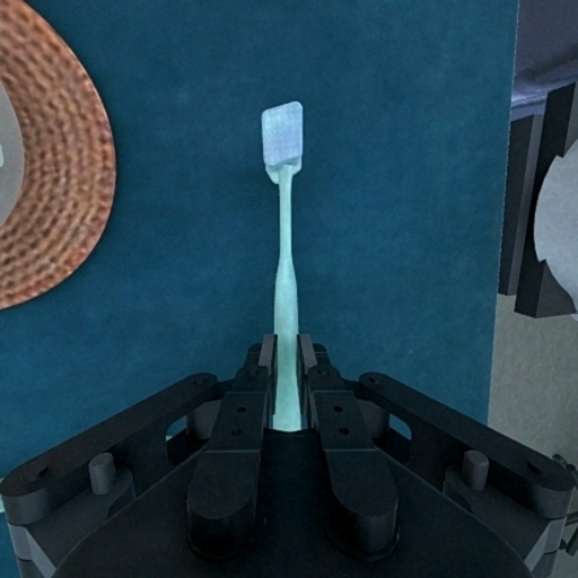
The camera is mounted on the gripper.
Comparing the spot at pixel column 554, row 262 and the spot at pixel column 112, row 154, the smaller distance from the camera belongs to the spot at pixel column 112, row 154.
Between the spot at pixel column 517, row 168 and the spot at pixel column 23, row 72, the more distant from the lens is the spot at pixel column 517, row 168.
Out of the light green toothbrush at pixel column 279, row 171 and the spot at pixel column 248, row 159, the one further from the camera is the spot at pixel column 248, row 159.
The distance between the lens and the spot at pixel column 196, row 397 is 3.9 inches.
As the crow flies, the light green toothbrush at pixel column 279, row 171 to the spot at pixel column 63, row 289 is 5.5 inches.
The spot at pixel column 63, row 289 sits 6.8 inches from the camera.
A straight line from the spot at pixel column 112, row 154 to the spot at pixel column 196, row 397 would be 5.4 inches long.
